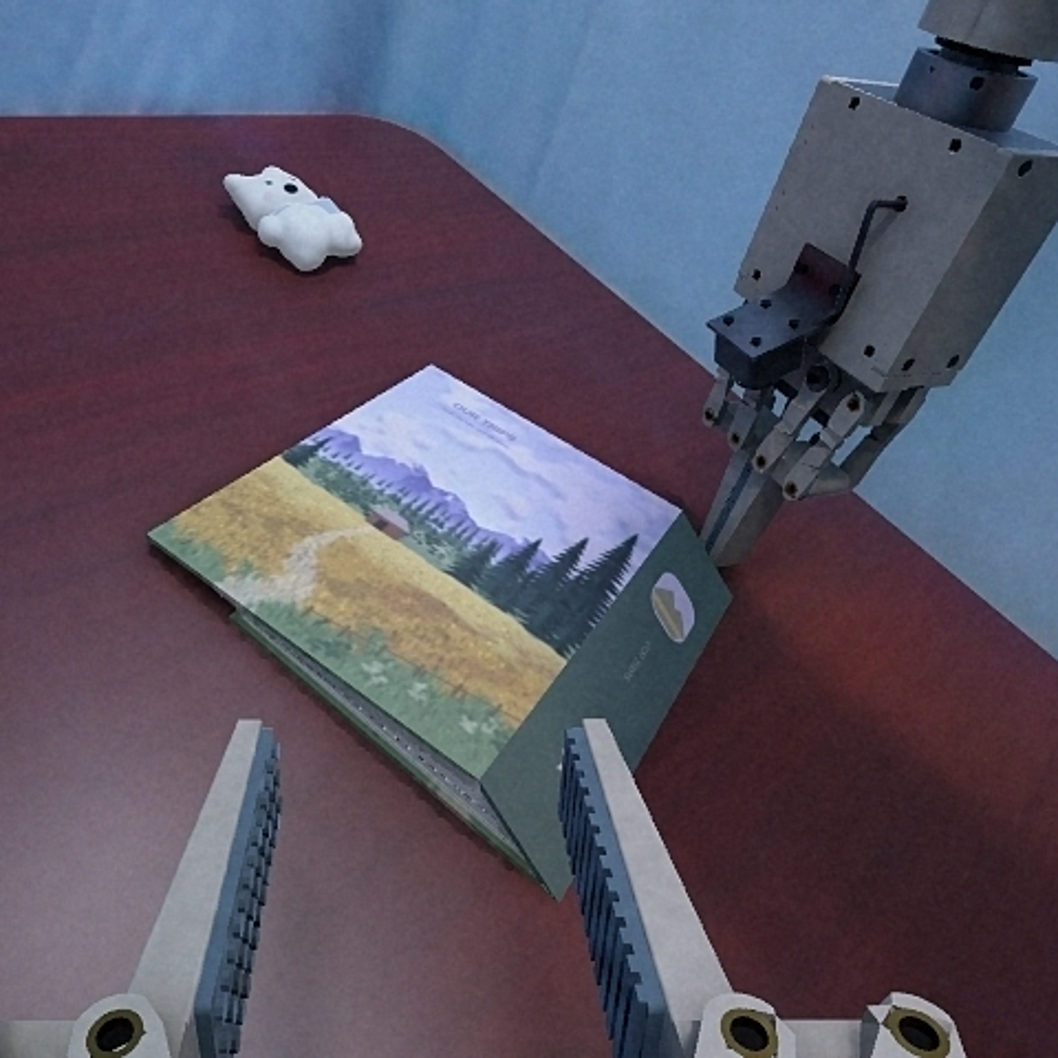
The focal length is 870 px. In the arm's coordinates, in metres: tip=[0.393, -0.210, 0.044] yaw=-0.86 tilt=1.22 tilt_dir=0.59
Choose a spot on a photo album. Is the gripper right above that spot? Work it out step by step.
Photo album: at (411, 567)
Spot straight below the gripper: (284, 954)
Gap right in the picture ≈ 0.031 m
Gap up in the picture ≈ 0.134 m
Picture right, in the arm's axes = (cos(yaw), sin(yaw)) = (cos(-0.86), sin(-0.86)) = (0.652, -0.758)
Picture up, in the arm's axes = (-sin(yaw), cos(yaw)) = (0.758, 0.652)
Move = gap right × picture right + gap up × picture up = 0.031 × (0.652, -0.758) + 0.134 × (0.758, 0.652) = (0.122, 0.064) m
Goal = tip + move = (0.393, -0.210) + (0.122, 0.064) = (0.515, -0.146) m
Distance to move = √(0.122² + 0.064²) = 0.138 m
Lined up (within 0.02 m)? 0.138 ≥ 0.02, so no
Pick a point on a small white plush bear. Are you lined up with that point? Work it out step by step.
Small white plush bear: at (294, 206)
Spot straight below the gripper: (284, 954)
Gap right in the picture ≈ -0.038 m
Gap up in the picture ≈ 0.362 m
Picture right, in the arm's axes = (cos(yaw), sin(yaw)) = (cos(-0.86), sin(-0.86)) = (0.652, -0.758)
Picture up, in the arm's axes = (-sin(yaw), cos(yaw)) = (0.758, 0.652)
Move = gap right × picture right + gap up × picture up = -0.038 × (0.652, -0.758) + 0.362 × (0.758, 0.652) = (0.250, 0.265) m
Goal = tip + move = (0.393, -0.210) + (0.250, 0.265) = (0.643, 0.055) m
Distance to move = √(0.250² + 0.265²) = 0.364 m
Lined up (within 0.02 m)? 0.364 ≥ 0.02, so no
